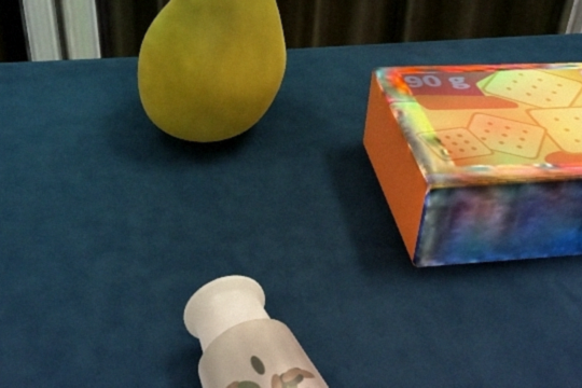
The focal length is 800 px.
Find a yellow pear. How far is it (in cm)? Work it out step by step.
Position in the image: (231, 53)
Edges: (137, 71), (284, 71)
Span in pixels = 284 - 137 = 147 px
True span ≈ 7.0 cm
Depth = focal length × true span / span in pixels = 800 × 7.0 / 147 = 38.1 cm
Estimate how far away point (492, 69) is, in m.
0.394
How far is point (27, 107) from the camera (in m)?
0.417
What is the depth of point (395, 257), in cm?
34.5
